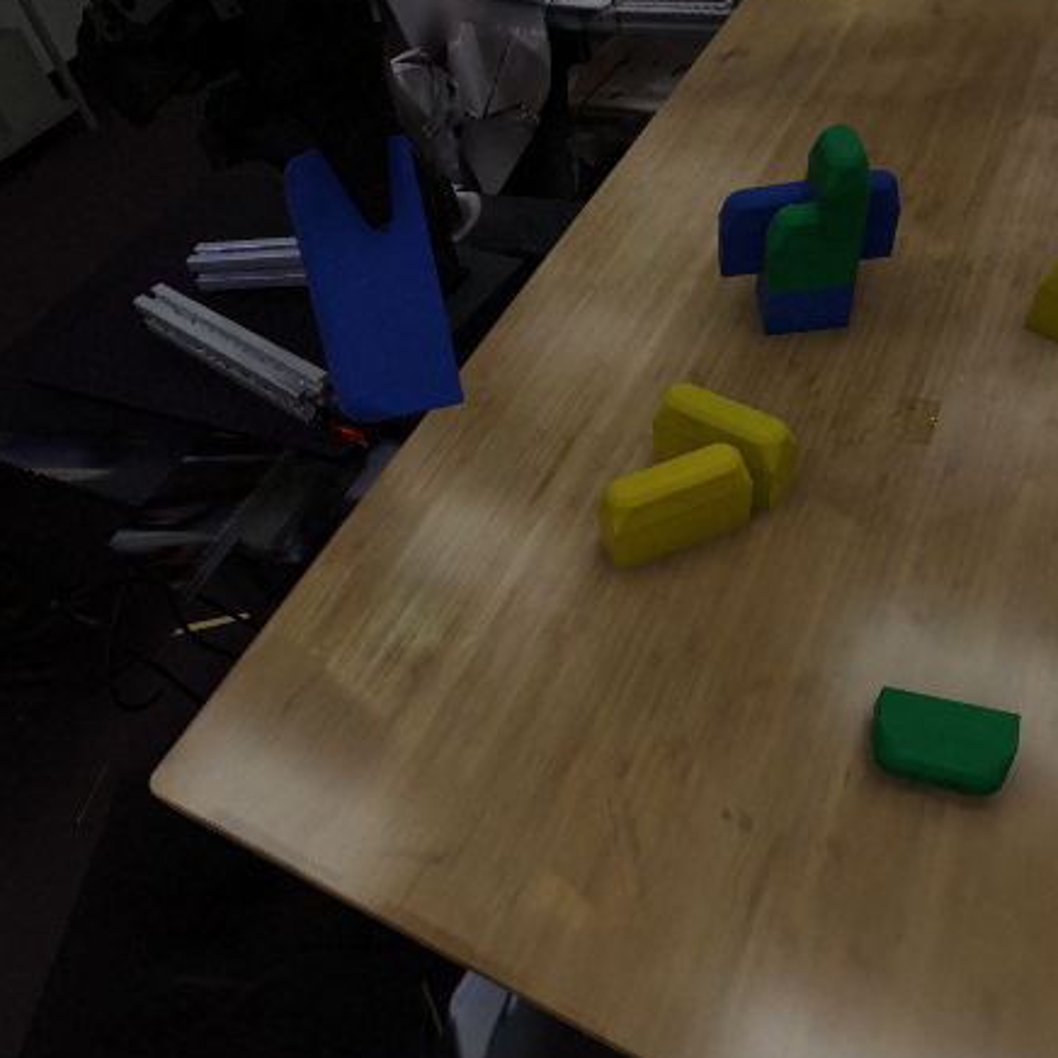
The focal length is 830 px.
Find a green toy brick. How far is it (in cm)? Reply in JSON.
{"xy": [901, 724], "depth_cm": 42.6}
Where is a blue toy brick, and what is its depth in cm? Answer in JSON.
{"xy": [399, 357], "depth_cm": 40.9}
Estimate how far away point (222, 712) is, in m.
0.549
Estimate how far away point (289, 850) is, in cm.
48.0
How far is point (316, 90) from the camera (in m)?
0.366
